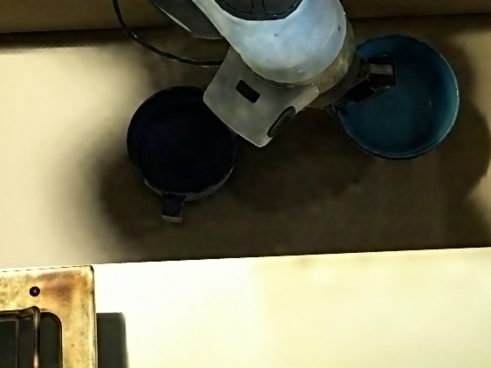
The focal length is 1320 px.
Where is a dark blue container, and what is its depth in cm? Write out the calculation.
Pixel: (157, 146)
Opposite edges: (143, 101), (213, 192)
Apparent size = sqrt((213 - 143)^2 + (192 - 101)^2) = 115 px
True size ≈ 11.0 cm
Depth = focal length * true size / apparent size = 1320 * 11.0 / 115 = 126.3 cm
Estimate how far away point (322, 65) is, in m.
1.009
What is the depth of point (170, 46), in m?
1.340
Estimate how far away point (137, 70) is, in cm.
133.1
